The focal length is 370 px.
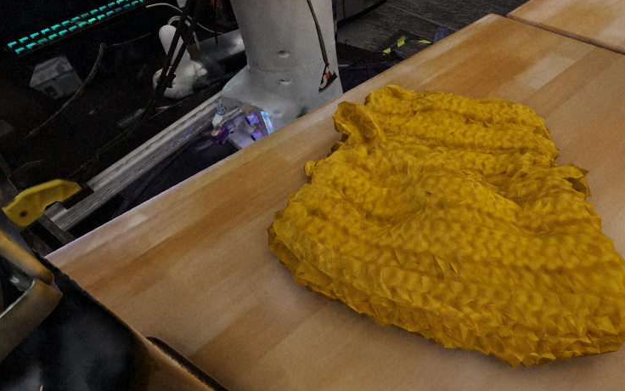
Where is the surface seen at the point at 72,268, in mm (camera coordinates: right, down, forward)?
(-148, 44, 248)

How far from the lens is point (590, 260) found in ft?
0.498

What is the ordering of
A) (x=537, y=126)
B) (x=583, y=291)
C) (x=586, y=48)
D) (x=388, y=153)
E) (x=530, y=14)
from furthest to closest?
(x=530, y=14) → (x=586, y=48) → (x=537, y=126) → (x=388, y=153) → (x=583, y=291)

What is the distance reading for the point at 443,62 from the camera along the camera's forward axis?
35.2 centimetres

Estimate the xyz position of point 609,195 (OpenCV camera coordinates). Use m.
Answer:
(0.197, 0.000, 0.225)

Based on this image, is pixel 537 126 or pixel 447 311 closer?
pixel 447 311

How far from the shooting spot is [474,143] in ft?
0.807

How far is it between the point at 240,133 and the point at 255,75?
128 millimetres

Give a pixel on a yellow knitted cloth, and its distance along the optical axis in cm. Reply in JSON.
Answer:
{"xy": [400, 223], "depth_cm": 19.4}

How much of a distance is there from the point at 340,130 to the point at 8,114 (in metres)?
0.781

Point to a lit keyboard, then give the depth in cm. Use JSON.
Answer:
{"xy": [85, 22], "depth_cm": 72.6}

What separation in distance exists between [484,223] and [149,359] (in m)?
0.155

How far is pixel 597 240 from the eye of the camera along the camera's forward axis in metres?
0.156

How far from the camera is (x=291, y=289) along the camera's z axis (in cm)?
21.7

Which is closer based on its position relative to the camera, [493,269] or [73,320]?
[73,320]

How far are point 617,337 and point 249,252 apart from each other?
190 millimetres

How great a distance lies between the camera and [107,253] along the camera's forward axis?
252mm

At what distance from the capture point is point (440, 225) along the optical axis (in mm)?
177

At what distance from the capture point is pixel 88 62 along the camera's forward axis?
0.758 m
